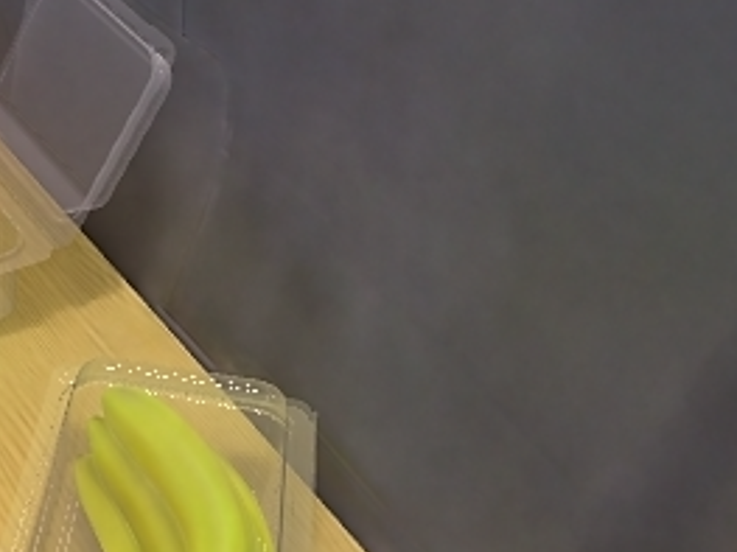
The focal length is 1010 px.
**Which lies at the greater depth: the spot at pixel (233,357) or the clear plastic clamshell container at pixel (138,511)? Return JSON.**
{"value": "spot at pixel (233,357)"}

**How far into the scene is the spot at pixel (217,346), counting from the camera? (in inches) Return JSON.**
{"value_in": 28.1}

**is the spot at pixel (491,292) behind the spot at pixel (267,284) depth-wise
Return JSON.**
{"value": false}

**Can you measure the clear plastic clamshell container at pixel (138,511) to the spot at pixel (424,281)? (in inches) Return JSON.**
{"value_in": 7.9}

